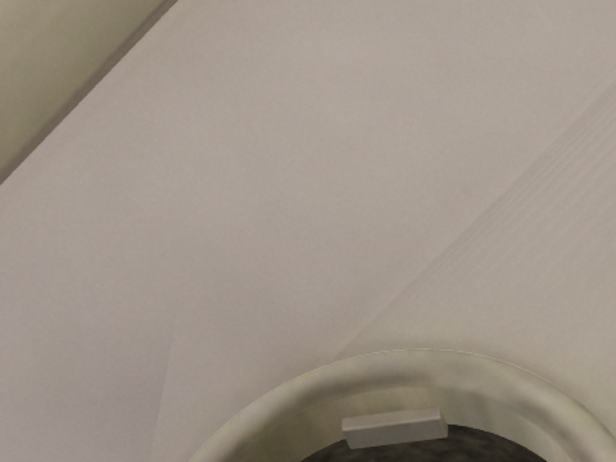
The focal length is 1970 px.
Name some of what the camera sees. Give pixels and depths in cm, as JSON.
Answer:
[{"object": "beige cable hole grommet", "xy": [255, 443], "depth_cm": 26.9}]

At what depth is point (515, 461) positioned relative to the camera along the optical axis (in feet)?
0.918

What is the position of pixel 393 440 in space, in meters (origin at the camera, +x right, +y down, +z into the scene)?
(0.012, 0.029, 0.273)

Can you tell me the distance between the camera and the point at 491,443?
279mm

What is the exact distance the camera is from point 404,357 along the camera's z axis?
271mm

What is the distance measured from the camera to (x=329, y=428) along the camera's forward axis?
27.4cm

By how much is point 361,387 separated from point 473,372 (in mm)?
16

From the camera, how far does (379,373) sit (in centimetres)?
27.0

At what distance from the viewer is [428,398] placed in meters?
0.270

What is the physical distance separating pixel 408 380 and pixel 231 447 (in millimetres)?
26

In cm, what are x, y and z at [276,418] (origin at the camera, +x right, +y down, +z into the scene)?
(-0.4, 2.6, 27.0)

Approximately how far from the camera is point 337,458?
0.930ft

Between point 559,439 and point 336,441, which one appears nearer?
point 559,439

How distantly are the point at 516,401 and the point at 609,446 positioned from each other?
0.047ft

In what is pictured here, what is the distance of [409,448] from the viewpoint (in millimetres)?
285
